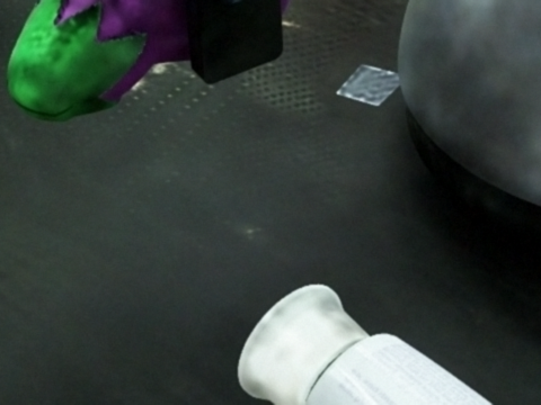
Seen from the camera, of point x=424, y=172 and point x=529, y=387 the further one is point x=424, y=172.
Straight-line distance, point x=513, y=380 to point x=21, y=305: 5 inches.
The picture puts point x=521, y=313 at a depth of 15 inches.
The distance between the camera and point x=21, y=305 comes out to 15 inches.
